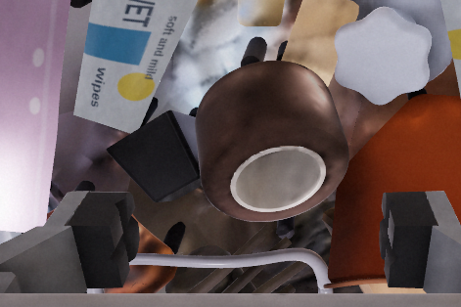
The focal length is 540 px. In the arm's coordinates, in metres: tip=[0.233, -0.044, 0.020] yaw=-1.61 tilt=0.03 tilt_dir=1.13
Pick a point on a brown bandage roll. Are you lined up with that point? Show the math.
Brown bandage roll: pixel (282, 128)
Going straight down, the gripper lands at: (276, 102)
Error right in the picture ≈ 0.005 m
Error up in the picture ≈ 0.013 m (measured parallel to the ground, though from here the point appears below the landing spot)
Picture right, in the arm's axes = (cos(yaw), sin(yaw)) = (cos(-1.61), sin(-1.61)) = (-0.039, -0.999)
Picture up, in the arm's axes = (-sin(yaw), cos(yaw)) = (0.999, -0.039)
Move = error right · picture right + error up · picture up = 0.005 · (-0.039, -0.999) + 0.013 · (0.999, -0.039) = (0.013, -0.006) m
Goal = tip + move = (0.233, -0.044) + (0.013, -0.006) = (0.246, -0.050) m
Length of the move = √(0.013² + (-0.006)²) = 0.014 m
Lined up (within 0.02 m)? 0.014 < 0.02, so yes
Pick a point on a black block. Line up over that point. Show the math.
Black block: pixel (159, 173)
Going straight down, the gripper lands at: (276, 102)
Error right in the picture ≈ -0.039 m
Error up in the picture ≈ -0.016 m
Picture right, in the arm's axes = (cos(yaw), sin(yaw)) = (cos(-1.61), sin(-1.61)) = (-0.039, -0.999)
Picture up, in the arm's axes = (-sin(yaw), cos(yaw)) = (0.999, -0.039)
Move = error right · picture right + error up · picture up = -0.039 · (-0.039, -0.999) + (-0.016) · (0.999, -0.039) = (-0.014, 0.040) m
Goal = tip + move = (0.233, -0.044) + (-0.014, 0.040) = (0.219, -0.004) m
Length of the move = √((-0.014)² + 0.040²) = 0.042 m
Lined up to begin with (within 0.02 m)? 0.042 ≥ 0.02, so no
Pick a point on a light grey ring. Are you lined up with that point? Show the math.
Light grey ring: pixel (310, 260)
Going straight down, the gripper lands at: (276, 102)
Error right in the picture ≈ 0.014 m
Error up in the picture ≈ -0.046 m
Picture right, in the arm's axes = (cos(yaw), sin(yaw)) = (cos(-1.61), sin(-1.61)) = (-0.039, -0.999)
Picture up, in the arm's axes = (-sin(yaw), cos(yaw)) = (0.999, -0.039)
Move = error right · picture right + error up · picture up = 0.014 · (-0.039, -0.999) + (-0.046) · (0.999, -0.039) = (-0.046, -0.012) m
Goal = tip + move = (0.233, -0.044) + (-0.046, -0.012) = (0.187, -0.056) m
Length of the move = √((-0.046)² + (-0.012)²) = 0.048 m
Lined up (within 0.02 m)? 0.048 ≥ 0.02, so no
